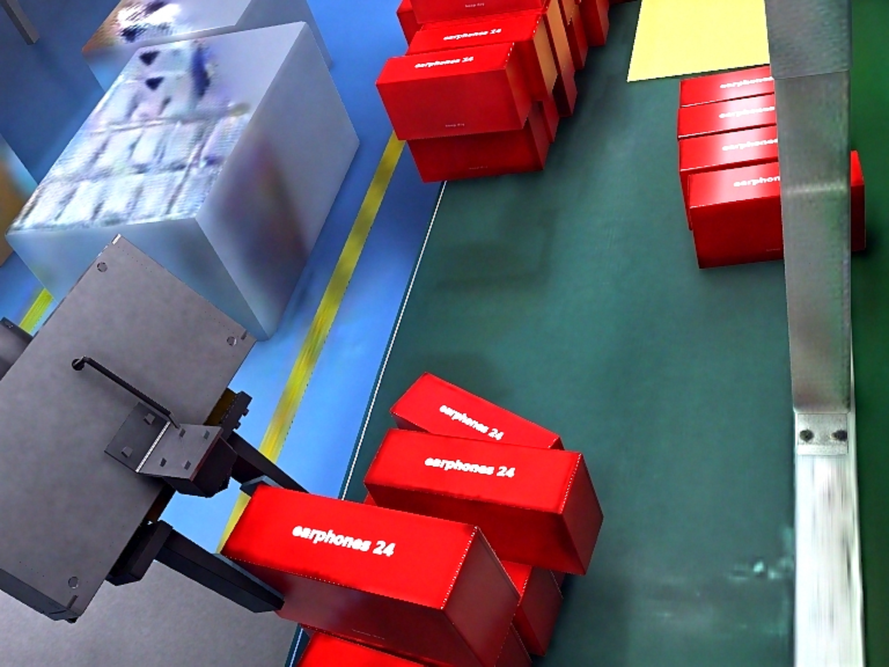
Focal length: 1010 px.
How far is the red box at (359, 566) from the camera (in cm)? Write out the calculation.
Real span ≈ 13.7 cm
Opposite edges: (232, 531), (516, 609)
Apparent span = √((516 - 232)² + (609 - 531)²) = 295 px
Depth = focal length · real span / apparent span = 1010 · 13.7 / 295 = 46.9 cm
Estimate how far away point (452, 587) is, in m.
0.413
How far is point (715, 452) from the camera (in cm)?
67.5
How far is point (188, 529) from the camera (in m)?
1.590
